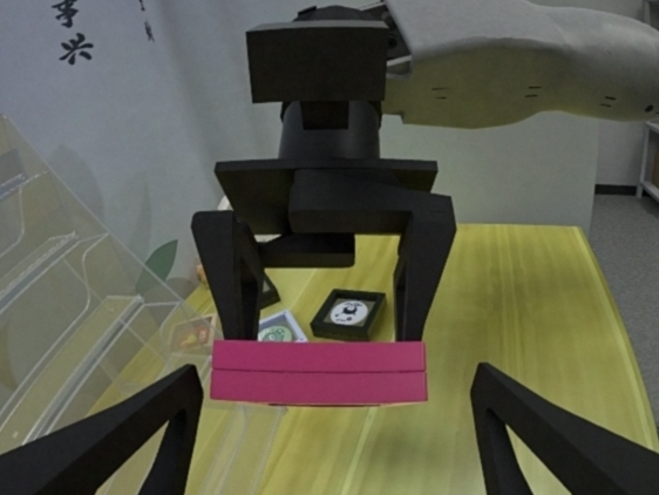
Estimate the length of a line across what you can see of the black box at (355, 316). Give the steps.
True size ≈ 7.3 cm
Endpoints: (316, 313), (382, 318)
Size in pixels = √((382 − 316)² + (318 − 313)²) = 66 px
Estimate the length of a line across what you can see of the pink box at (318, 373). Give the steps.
True size ≈ 2.0 cm
Endpoints: (318, 406), (319, 342)
Size in pixels = √((319 − 318)² + (406 − 342)²) = 64 px
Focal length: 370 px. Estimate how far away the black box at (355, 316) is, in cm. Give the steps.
Distance = focal length × true size / size in pixels = 370 × 7.3 / 66 = 40.9 cm
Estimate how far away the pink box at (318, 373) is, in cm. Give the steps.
Distance = focal length × true size / size in pixels = 370 × 2.0 / 64 = 11.6 cm
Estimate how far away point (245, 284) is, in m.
0.187
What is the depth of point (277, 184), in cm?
16.7
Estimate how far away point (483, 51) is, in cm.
18.6
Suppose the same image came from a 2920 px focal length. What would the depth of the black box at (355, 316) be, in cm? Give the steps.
Distance = focal length × true size / size in pixels = 2920 × 7.3 / 66 = 323.0 cm
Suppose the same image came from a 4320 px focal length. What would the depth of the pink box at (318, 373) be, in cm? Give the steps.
Distance = focal length × true size / size in pixels = 4320 × 2.0 / 64 = 135.0 cm
